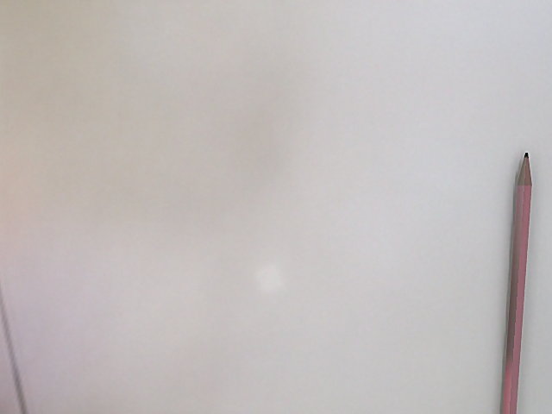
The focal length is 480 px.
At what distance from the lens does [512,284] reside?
0.27m

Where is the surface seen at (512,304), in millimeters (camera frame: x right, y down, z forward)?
(134, 55, 273)

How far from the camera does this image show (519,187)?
0.26m

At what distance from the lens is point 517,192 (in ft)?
0.87

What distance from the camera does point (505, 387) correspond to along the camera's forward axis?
0.28 m

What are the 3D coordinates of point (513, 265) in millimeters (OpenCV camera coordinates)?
(133, 33, 271)

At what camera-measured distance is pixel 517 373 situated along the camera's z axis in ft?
0.91

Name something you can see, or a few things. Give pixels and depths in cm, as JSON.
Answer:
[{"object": "pink pencil", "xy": [522, 241], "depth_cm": 26.6}]

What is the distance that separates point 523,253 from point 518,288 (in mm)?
20

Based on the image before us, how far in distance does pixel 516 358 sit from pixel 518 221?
80 millimetres

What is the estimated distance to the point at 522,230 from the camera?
0.868ft

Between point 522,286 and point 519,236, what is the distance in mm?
29

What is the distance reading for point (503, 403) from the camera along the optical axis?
285 millimetres

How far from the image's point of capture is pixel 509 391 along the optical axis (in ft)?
0.92

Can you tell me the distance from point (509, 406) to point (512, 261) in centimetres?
8.7
